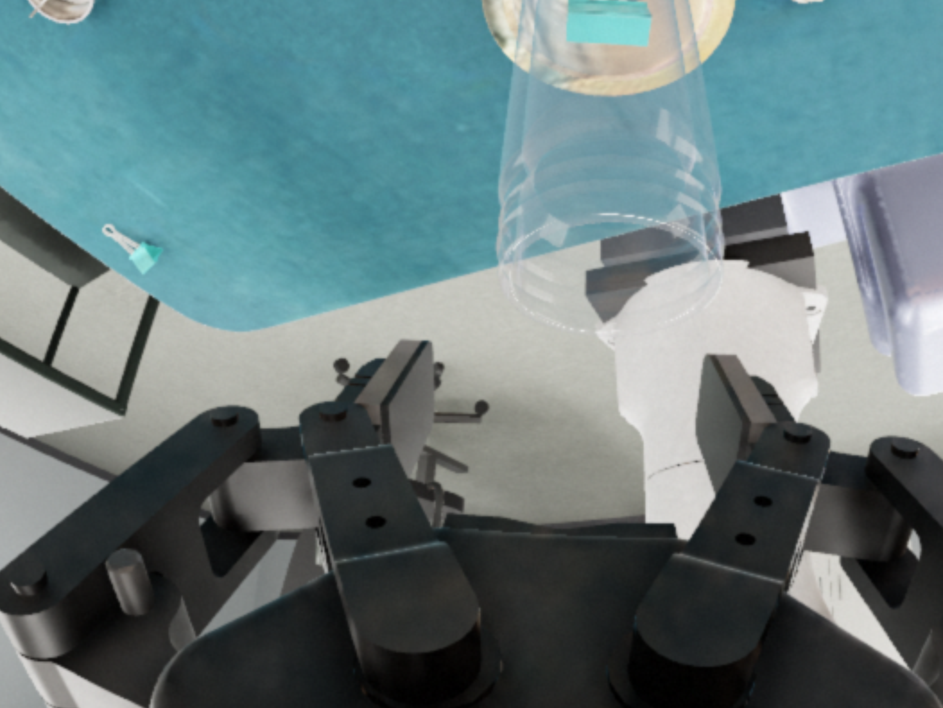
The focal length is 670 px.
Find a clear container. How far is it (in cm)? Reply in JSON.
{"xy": [587, 101], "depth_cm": 17.4}
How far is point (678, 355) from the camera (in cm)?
45.1
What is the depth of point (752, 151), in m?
0.394
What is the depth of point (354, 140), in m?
0.394
